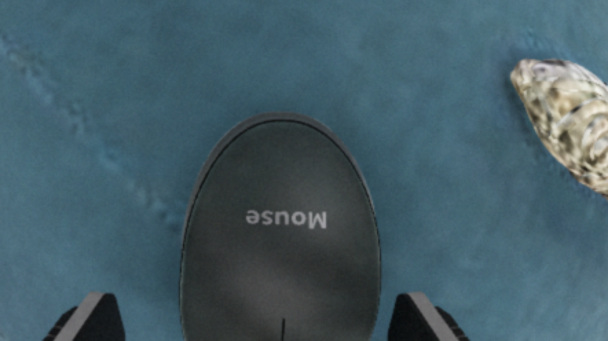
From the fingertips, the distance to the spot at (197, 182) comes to 0.04 m.
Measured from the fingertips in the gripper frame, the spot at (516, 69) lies 0.10 m right, 0.08 m up and 0.02 m forward.
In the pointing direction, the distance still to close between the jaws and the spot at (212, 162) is 0.01 m.
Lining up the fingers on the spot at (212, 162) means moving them 0.01 m left and 0.05 m up.
